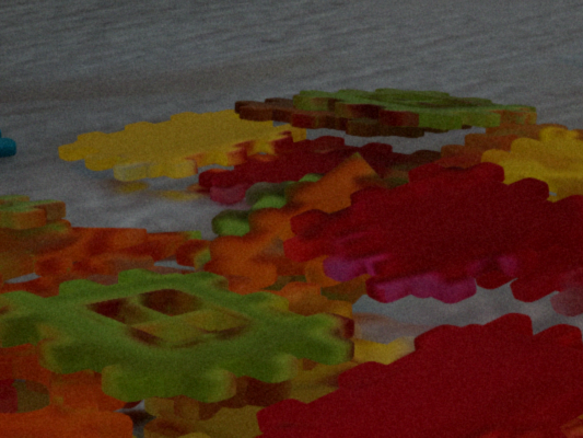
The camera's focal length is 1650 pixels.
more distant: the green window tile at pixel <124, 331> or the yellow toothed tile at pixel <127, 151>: yellow toothed tile
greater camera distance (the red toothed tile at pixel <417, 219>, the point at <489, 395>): red toothed tile at pixel <417, 219>
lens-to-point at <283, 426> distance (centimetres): 25
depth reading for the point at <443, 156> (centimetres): 40
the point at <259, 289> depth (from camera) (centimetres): 31
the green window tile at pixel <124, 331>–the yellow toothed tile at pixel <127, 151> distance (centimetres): 15
